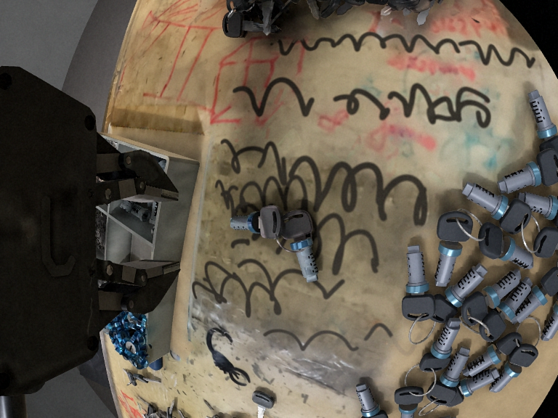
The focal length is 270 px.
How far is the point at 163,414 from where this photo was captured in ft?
1.062

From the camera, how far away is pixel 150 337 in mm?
259

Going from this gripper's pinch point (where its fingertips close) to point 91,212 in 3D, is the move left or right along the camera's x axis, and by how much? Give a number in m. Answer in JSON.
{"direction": "right", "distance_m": 0.017}

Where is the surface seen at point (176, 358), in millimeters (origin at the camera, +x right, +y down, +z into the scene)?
(-131, 193, 300)

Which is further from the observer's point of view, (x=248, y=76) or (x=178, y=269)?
(x=248, y=76)

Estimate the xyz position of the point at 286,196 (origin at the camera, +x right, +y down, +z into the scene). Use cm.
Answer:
(0.6, -1.0, 22.1)

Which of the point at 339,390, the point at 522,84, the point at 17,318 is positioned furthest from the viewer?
the point at 339,390

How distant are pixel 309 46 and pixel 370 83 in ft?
0.204

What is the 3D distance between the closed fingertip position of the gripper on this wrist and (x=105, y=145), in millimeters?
74

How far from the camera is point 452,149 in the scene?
16.5 cm

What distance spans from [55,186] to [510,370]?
0.941 feet

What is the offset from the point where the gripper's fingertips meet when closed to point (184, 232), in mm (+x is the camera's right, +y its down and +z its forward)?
(-20, 10, 104)

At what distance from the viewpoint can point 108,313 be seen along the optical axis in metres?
0.097

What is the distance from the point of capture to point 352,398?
20.8 cm

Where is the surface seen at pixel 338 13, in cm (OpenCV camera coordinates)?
(4.9, -16.1, 18.3)

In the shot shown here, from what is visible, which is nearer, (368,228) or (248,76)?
(368,228)

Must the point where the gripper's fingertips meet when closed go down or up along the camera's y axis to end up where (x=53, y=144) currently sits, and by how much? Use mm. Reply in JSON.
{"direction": "up", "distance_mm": 32}

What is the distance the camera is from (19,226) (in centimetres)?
4.5

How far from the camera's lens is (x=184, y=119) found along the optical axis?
0.854ft

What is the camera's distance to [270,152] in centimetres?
22.4

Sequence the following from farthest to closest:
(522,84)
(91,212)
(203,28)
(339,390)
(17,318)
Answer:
(203,28) > (339,390) > (522,84) > (91,212) > (17,318)

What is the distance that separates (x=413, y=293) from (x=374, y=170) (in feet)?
0.307

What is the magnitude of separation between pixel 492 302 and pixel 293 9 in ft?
0.937

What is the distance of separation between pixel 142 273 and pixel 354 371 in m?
0.194

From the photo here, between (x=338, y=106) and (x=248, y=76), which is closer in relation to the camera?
(x=338, y=106)

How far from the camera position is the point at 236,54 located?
230 millimetres

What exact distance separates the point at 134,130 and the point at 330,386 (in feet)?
1.164
